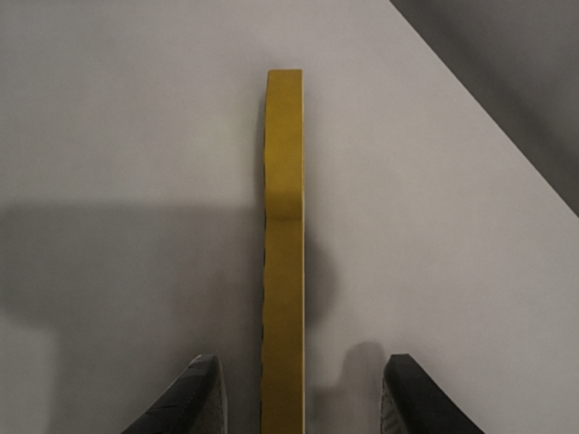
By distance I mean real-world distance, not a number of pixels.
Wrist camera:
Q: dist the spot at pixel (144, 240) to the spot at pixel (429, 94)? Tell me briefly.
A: That's roughly 84 millimetres.
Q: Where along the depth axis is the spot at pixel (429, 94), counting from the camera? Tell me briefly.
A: I'd estimate 159 millimetres.
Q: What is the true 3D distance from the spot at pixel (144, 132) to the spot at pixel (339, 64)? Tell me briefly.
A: Roughly 57 millimetres in a straight line.
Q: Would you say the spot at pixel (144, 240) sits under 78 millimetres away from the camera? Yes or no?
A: No.
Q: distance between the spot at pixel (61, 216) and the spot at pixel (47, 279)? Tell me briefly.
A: ~17 millimetres
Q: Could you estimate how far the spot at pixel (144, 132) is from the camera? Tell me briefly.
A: It's roughly 158 millimetres from the lens.
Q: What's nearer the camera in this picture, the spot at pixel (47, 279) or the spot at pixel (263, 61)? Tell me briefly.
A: I'd say the spot at pixel (47, 279).
